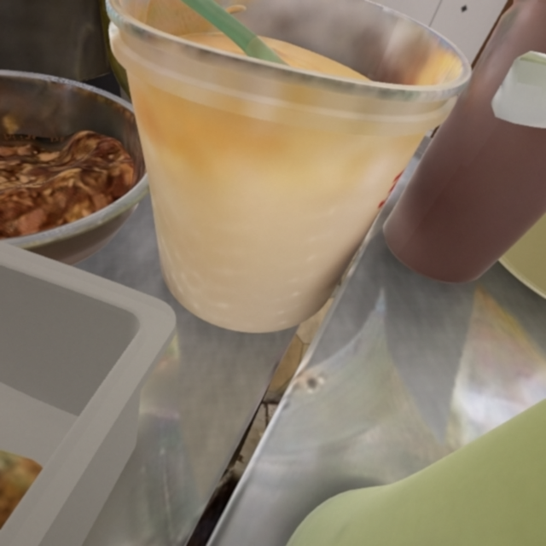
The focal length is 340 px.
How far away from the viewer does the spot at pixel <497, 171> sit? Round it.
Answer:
16 centimetres
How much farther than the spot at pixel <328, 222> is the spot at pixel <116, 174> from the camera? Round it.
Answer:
8 centimetres
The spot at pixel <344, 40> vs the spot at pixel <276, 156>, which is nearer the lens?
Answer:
the spot at pixel <276, 156>
